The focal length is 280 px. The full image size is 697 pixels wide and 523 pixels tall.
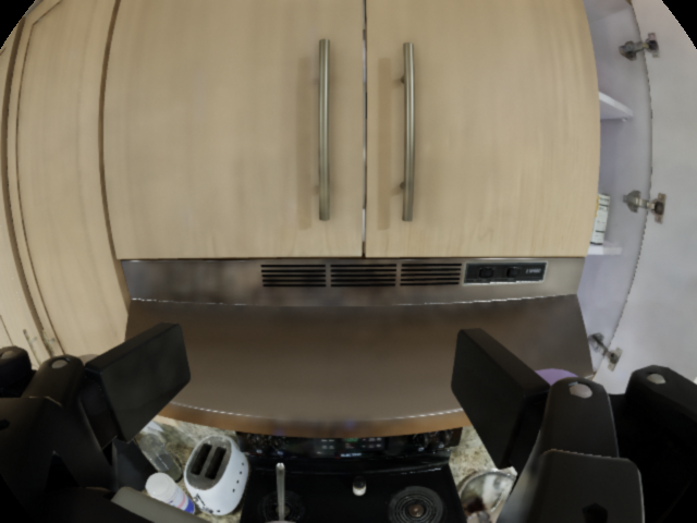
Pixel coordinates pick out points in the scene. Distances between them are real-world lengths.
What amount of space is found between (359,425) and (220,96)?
1.310ft

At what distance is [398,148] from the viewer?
30.0 cm

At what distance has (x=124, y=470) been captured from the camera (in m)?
0.584

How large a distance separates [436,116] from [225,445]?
43.43 inches

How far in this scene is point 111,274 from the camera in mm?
339

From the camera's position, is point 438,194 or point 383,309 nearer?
point 438,194

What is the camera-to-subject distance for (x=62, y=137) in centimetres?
26.3

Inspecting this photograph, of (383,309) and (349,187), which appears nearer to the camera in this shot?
(349,187)

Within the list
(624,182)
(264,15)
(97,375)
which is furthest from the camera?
(624,182)

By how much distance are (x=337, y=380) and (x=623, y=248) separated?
682 millimetres

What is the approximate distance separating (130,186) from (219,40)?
22.9cm

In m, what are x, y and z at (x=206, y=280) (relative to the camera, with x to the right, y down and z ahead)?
(-0.193, 0.026, 0.348)

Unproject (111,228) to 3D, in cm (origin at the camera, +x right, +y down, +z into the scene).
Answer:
(-35.9, -5.0, 31.8)

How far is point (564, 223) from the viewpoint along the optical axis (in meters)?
0.332

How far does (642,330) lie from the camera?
35.7 cm

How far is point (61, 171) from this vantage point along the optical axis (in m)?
0.282

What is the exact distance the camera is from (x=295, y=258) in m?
0.343
